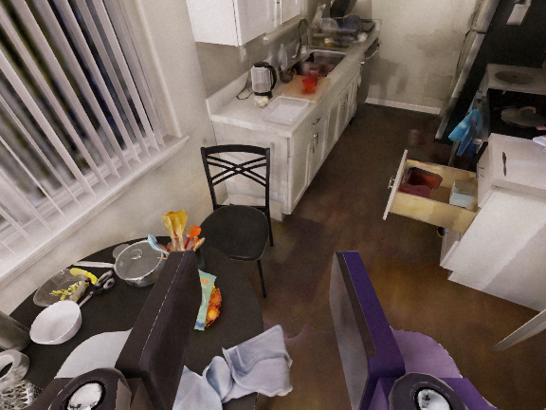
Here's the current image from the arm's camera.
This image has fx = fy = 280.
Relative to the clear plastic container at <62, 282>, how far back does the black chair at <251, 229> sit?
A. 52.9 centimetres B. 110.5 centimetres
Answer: A.
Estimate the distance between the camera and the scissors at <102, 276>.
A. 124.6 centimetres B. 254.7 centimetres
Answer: A.
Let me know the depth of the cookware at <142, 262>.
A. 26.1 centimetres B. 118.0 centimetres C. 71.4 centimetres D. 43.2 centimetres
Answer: B.
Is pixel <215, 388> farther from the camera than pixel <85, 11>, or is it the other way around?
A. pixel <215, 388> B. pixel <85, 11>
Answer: B.
